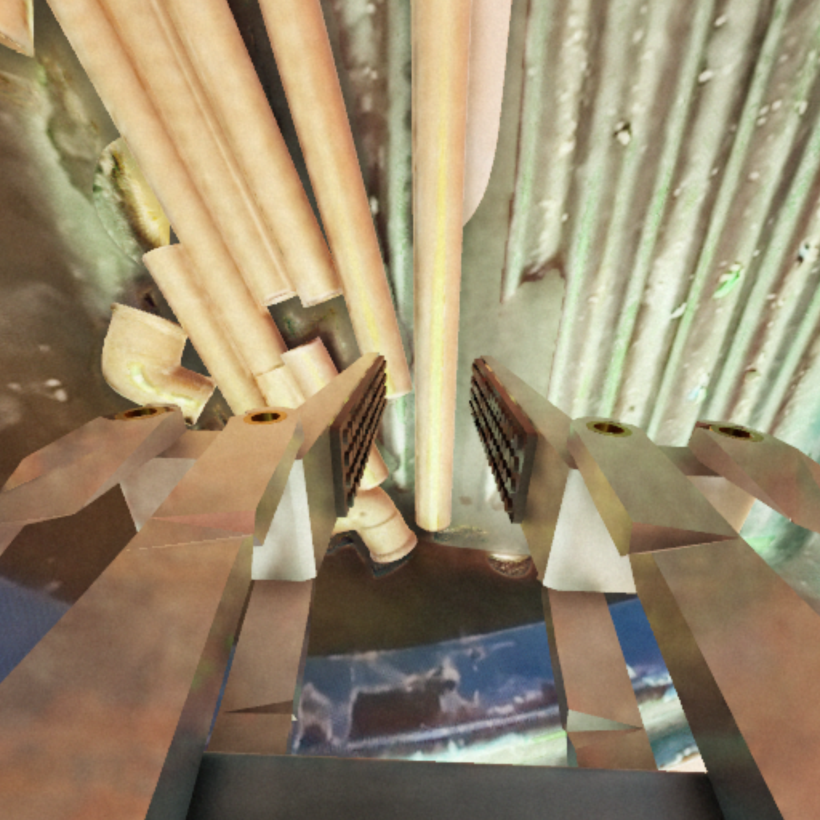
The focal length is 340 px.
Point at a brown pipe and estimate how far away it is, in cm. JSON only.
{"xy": [140, 12], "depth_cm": 11.0}
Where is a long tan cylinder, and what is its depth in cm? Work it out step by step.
Position in the image: (104, 34)
Edges: (134, 158), (176, 137)
Size in pixels = √((176 − 134)² + (158 − 137)²) = 47 px
Real size ≈ 1.7 cm
Depth = focal length × real size ÷ size in pixels = 340 × 1.7 ÷ 47 = 12.3 cm
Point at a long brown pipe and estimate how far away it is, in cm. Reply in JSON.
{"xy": [434, 175], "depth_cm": 12.2}
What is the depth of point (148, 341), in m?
0.15
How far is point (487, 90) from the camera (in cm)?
12.3
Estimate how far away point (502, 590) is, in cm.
20.0
